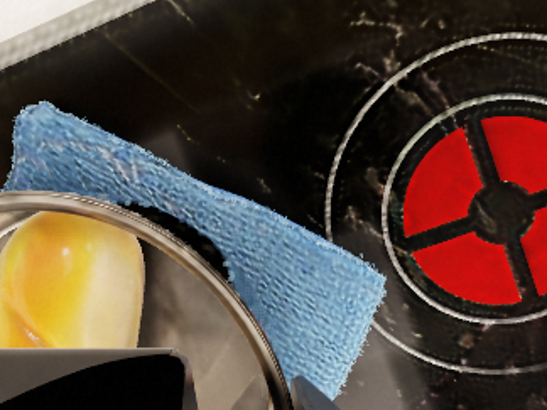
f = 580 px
**what is distance of the surface at (436,306) to the camera
Answer in inches.**
6.3 inches

**what is distance of the surface at (78,14) to the camera
Answer in inches.**
6.1 inches

**what is distance of the surface at (346,356) to the camera
Answer in inches.**
6.1 inches

**what is distance of the surface at (433,221) to the camera
Answer in inches.**
6.1 inches

